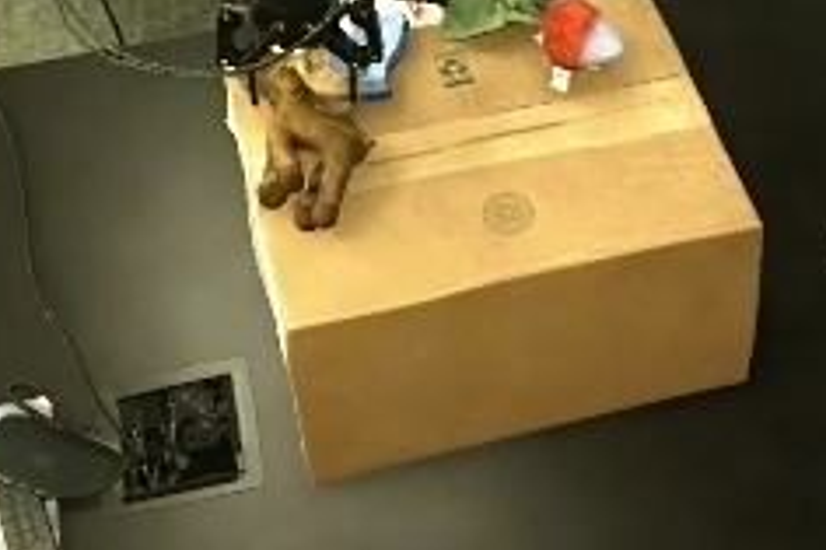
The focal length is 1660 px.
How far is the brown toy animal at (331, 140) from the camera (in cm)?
159.9
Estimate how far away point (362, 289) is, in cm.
152.1
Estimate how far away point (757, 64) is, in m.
2.063
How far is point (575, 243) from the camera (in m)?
1.540
